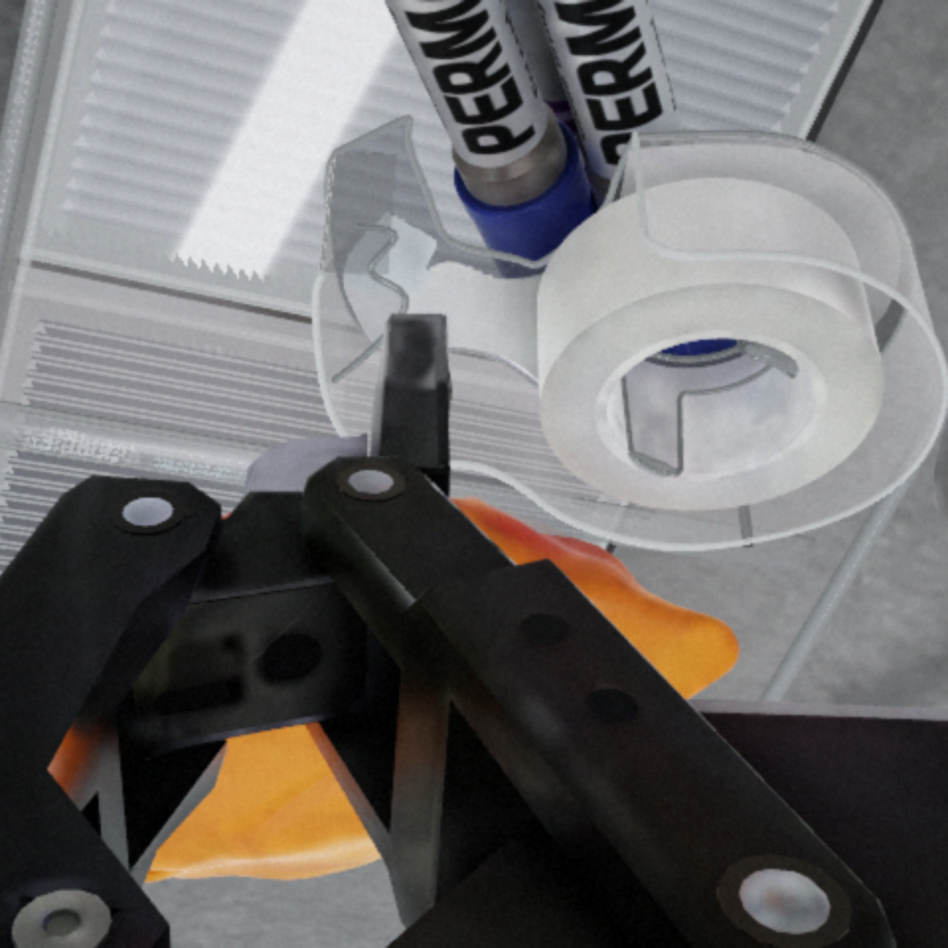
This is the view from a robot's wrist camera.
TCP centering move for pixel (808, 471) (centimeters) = 2 to the right, 2 down
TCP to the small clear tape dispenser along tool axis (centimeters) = 3
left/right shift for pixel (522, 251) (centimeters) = 2 to the left
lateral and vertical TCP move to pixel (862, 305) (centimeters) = 2 to the right, 1 up
